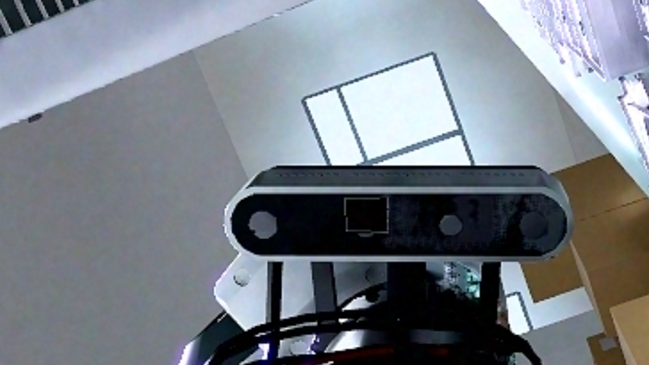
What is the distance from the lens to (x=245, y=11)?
471 millimetres

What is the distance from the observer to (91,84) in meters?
0.49

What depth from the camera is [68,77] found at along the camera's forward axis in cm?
49.2

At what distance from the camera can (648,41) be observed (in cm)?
52.0

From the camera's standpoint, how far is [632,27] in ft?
1.70

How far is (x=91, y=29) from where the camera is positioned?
19.01 inches

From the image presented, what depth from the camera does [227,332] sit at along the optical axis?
437mm

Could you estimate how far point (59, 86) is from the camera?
19.47 inches

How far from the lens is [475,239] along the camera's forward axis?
0.987ft

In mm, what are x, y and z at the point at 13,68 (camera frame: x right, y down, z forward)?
(-165, -62, 494)
